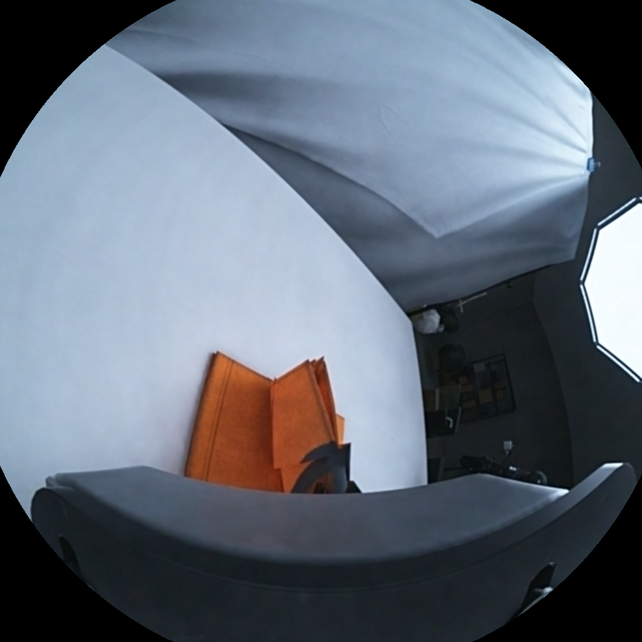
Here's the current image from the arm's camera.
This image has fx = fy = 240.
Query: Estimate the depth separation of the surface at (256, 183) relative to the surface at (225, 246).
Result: 3.1 inches
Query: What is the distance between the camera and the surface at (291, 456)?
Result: 6.7 inches
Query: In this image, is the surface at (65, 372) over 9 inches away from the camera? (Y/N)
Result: N
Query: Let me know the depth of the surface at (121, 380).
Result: 5.4 inches
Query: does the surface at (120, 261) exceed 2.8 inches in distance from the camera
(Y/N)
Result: Y
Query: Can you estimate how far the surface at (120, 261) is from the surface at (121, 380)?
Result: 3.9 inches
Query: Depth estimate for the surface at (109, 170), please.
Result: 5.6 inches
